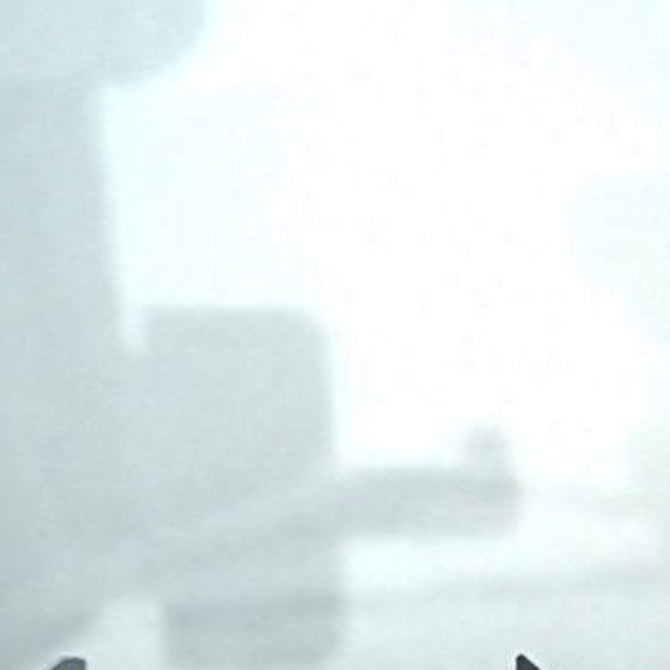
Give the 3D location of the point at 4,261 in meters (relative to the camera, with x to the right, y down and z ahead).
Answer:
(-0.061, -0.014, 0.187)

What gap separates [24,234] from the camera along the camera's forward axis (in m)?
0.187

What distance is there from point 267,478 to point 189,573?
23 mm

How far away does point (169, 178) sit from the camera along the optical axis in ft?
0.607

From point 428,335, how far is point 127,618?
0.076 m

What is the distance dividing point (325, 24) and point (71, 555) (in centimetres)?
10.8

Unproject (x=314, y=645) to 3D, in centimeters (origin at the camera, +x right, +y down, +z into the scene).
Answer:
(-0.4, 5.7, 19.1)

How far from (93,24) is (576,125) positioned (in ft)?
0.297

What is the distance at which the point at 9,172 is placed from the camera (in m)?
0.186

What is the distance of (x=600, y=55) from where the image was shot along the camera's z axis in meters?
0.181

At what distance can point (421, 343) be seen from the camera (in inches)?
7.33

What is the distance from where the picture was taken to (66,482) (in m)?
0.190

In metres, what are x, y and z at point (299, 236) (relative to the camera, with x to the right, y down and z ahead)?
(-0.006, -0.018, 0.185)

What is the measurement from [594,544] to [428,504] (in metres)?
0.031

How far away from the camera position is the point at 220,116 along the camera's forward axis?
184 millimetres

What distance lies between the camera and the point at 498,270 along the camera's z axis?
0.185 meters

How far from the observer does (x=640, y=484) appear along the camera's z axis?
18.7 cm
